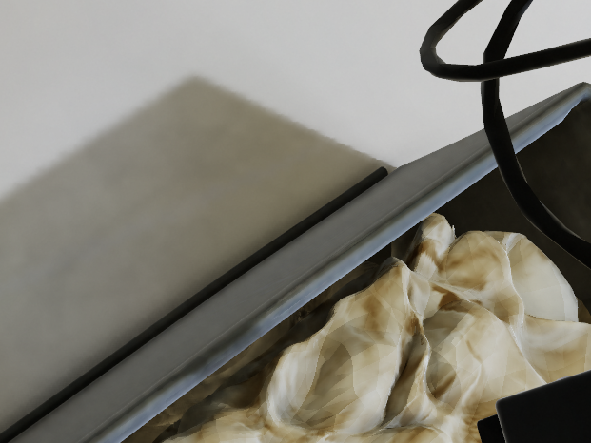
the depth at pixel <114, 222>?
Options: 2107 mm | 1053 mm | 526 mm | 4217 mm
1053 mm
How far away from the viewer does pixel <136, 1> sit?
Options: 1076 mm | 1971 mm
1076 mm
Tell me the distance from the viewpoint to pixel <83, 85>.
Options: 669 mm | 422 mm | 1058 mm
1058 mm
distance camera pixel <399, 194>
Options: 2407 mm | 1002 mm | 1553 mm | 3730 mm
1002 mm
